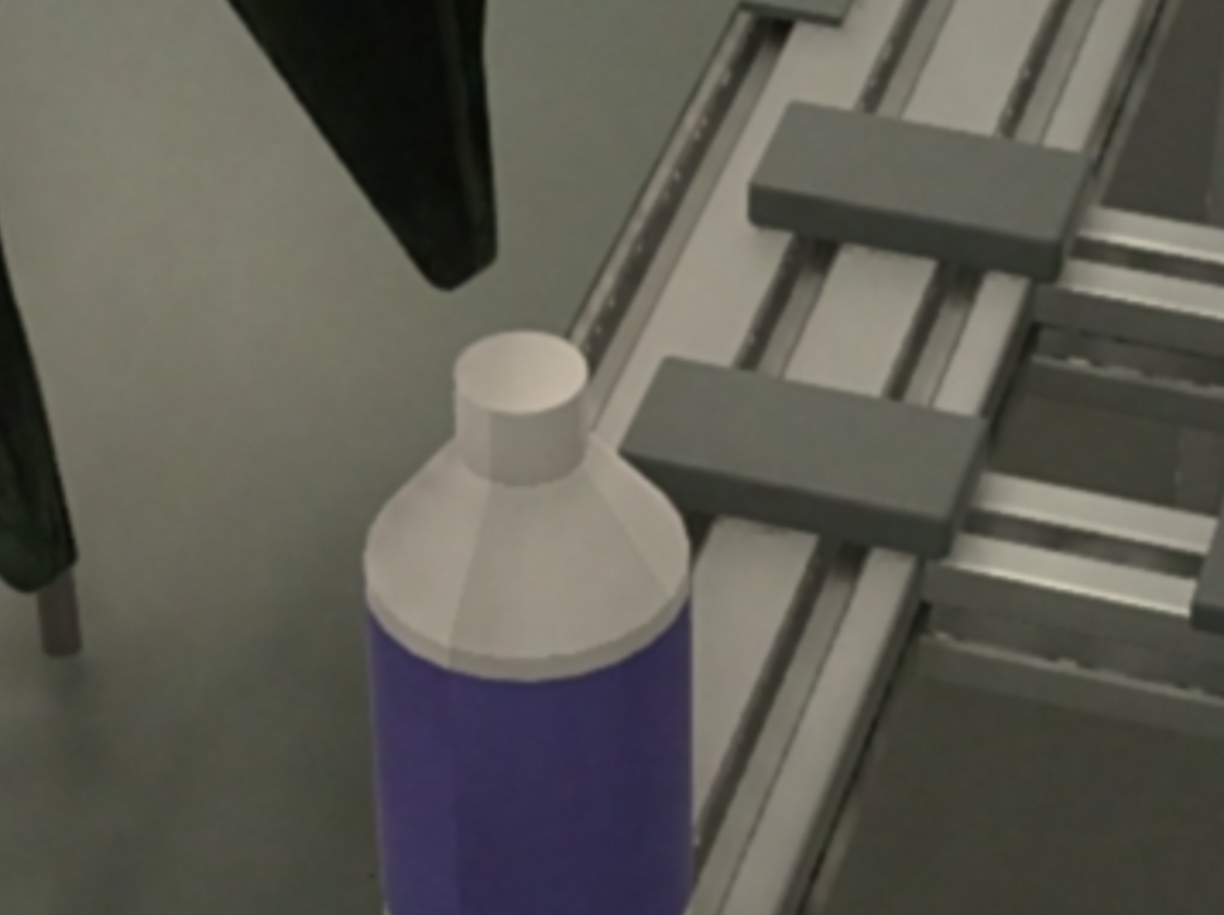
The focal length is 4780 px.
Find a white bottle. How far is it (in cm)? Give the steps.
Location: (553, 556)
Edge pixels: (374, 736), (691, 736)
Size in pixels = 691 - 374 = 317 px
Actual size ≈ 4.9 cm
Depth = focal length · actual size / size in pixels = 4780 · 4.9 / 317 = 73.9 cm
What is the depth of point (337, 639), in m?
0.872
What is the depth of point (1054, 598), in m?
0.886
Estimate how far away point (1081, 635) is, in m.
0.901
